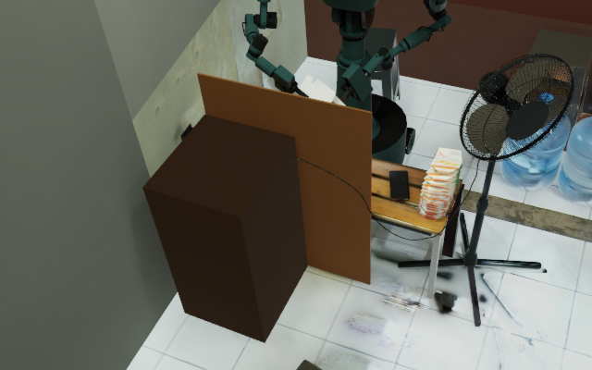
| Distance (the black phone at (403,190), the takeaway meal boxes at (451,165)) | 0.25 meters |
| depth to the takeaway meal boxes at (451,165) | 2.51 meters |
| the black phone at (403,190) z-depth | 2.68 meters |
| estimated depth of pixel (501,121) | 2.13 meters |
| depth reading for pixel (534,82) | 2.16 meters |
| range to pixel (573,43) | 3.26 meters |
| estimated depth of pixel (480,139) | 2.17 meters |
